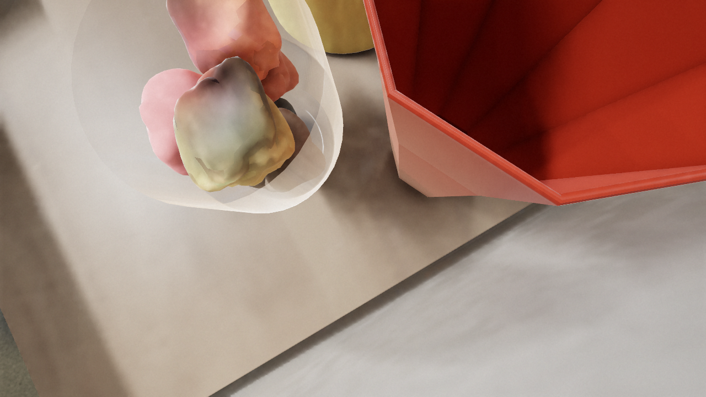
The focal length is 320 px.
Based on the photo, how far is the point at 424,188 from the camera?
0.158 meters

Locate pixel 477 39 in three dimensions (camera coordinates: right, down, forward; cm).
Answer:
(4.9, -6.2, 12.4)

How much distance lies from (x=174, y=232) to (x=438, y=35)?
0.188 m

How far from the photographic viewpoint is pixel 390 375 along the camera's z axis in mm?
109

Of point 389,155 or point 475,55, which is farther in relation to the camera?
point 389,155

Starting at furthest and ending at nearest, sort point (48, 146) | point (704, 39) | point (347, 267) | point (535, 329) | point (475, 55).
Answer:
point (48, 146)
point (347, 267)
point (475, 55)
point (535, 329)
point (704, 39)

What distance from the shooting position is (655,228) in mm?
103

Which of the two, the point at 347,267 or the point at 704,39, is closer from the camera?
the point at 704,39

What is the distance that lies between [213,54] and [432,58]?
8.5 centimetres

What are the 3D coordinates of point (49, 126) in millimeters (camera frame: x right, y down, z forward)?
(-207, -49, 216)

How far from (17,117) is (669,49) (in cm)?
33.9

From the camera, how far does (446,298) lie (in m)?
0.150

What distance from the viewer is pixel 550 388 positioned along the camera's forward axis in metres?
0.065

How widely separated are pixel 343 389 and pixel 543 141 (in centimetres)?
11.9

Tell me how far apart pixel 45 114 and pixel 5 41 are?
0.065m

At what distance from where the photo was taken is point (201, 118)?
0.097m

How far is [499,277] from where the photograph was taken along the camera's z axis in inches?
5.42

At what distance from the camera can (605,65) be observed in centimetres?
8.9

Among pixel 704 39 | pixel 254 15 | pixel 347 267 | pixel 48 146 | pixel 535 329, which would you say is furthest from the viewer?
pixel 48 146

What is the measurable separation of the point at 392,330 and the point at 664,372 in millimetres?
106

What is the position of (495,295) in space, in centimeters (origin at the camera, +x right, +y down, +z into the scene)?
(5.5, 3.8, 12.3)

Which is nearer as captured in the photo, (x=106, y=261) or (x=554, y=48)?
(x=554, y=48)

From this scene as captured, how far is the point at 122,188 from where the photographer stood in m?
0.208
